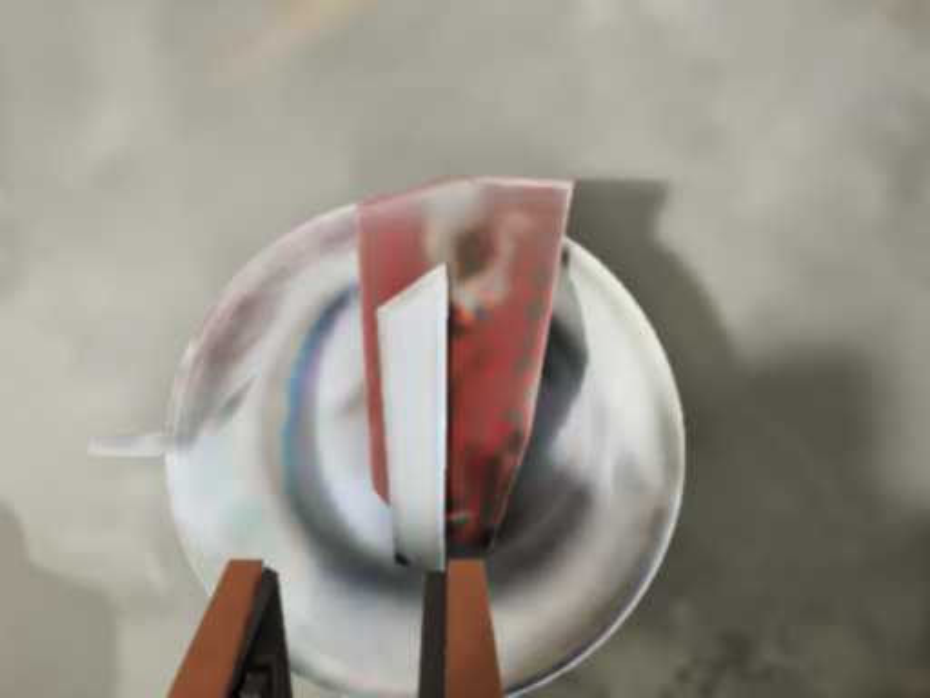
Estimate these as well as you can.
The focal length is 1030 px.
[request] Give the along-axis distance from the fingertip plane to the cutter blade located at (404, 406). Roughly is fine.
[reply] The cutter blade located at (404, 406) is 6cm ahead.
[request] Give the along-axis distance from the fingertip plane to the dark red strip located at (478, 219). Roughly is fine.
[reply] The dark red strip located at (478, 219) is 5cm ahead.
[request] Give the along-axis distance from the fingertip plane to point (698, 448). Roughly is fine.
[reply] Point (698, 448) is 8cm ahead.
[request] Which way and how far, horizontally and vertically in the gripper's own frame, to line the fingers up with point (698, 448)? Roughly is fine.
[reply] The sideways and vertical offset from the gripper's axis to point (698, 448) is 6cm right and 2cm down.
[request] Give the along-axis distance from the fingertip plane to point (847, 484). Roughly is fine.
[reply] Point (847, 484) is 8cm ahead.
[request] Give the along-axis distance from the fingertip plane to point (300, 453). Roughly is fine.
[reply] Point (300, 453) is 7cm ahead.
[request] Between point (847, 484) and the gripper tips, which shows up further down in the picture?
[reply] In the picture, the gripper tips appear further down.
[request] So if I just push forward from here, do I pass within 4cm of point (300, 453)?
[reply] Yes
